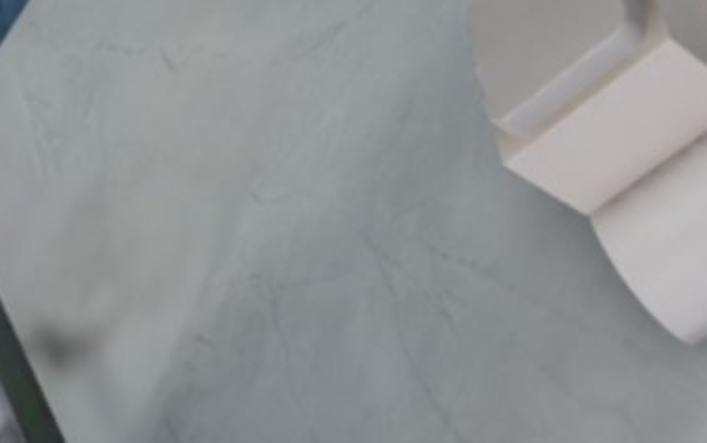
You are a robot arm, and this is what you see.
**Quick one: point <191, 313> or the small white toy brick located at <547, 48>, which is farther out from the camera? Reply in plain English.**
Between the small white toy brick located at <547, 48> and point <191, 313>, the more distant from the lens is point <191, 313>.

**Quick one: point <157, 161> or point <38, 2>, which is farther out from the camera? Reply in plain English.**
Between point <38, 2> and point <157, 161>, the more distant from the lens is point <38, 2>.

**Quick one: point <259, 173> or point <414, 239>, which is farther out from the camera? Reply in plain English.**
Between point <414, 239> and point <259, 173>, the more distant from the lens is point <259, 173>.

**Quick one: point <125, 133> or point <704, 307>, which is farther out from the camera? Reply in plain English.**
Between point <704, 307> and point <125, 133>, the more distant from the lens is point <125, 133>.

**The small white toy brick located at <547, 48> is how far from point <191, 313>, in centimeters? Reply in plain English.**
The segment joining point <191, 313> and the small white toy brick located at <547, 48> has a length of 14.9 centimetres.

